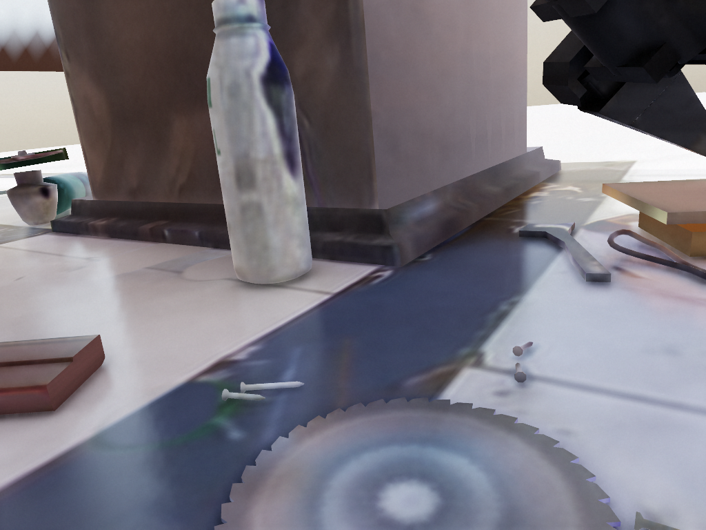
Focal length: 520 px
Query: Which is closer to the camera if you compare the spanner at (589, 264) and the reddish brown wooden plank at (22, 372)?
Result: The reddish brown wooden plank
Query: Which is closer to the camera if you compare pixel (81, 172) and the long flat brown board at (669, 204)?
Result: The long flat brown board at (669, 204)
Query: Which is closer to the camera if you compare the bottle at (271, 131) and pixel (538, 228)?
Result: The bottle at (271, 131)
